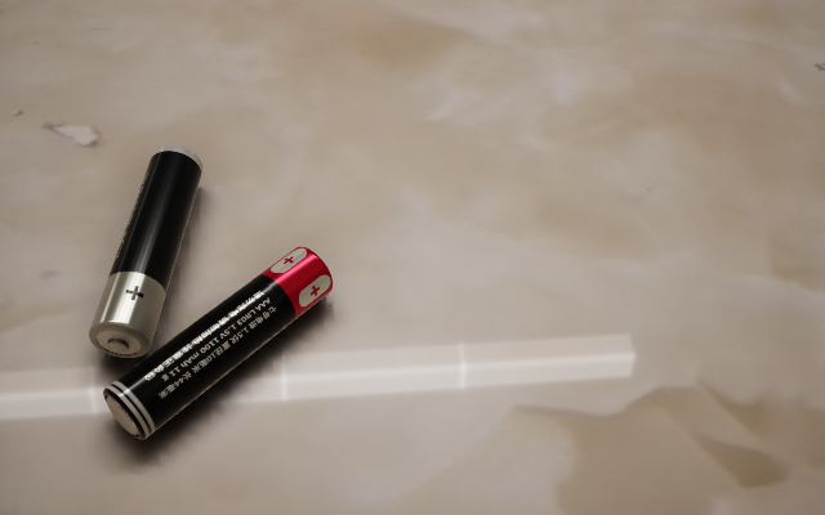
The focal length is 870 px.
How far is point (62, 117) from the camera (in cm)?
18.2
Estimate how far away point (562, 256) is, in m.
0.17
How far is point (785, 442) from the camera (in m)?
0.15
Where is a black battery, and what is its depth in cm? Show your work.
Position in the image: (304, 271)
Edge pixels: (117, 419), (320, 258)
Size in pixels = sqrt((320 - 117)^2 + (419 - 258)^2) = 259 px
Real size ≈ 4.2 cm
Distance from the camera = focal length * real size / size in pixels = 870 * 4.2 / 259 = 14.1 cm
